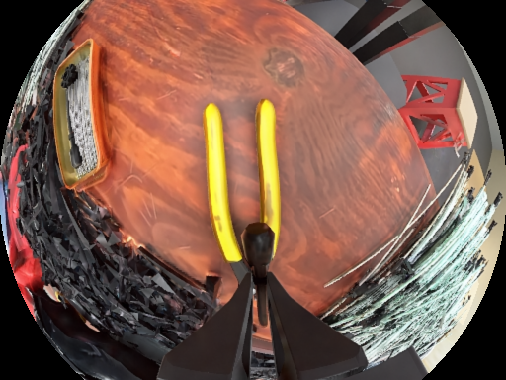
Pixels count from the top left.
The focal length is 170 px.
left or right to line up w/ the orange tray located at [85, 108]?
Left

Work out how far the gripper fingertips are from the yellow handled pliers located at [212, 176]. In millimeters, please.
73mm

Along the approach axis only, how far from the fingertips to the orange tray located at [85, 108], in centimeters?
3.5cm

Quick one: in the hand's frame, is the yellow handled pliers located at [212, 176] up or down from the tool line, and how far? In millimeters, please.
Up by 58mm

